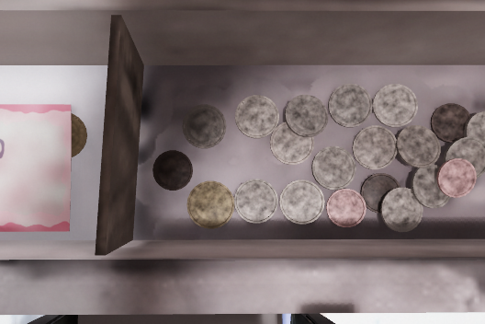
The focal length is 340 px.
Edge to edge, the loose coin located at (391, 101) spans 2.3 centimeters.
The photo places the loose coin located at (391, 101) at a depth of 18.2 centimeters.
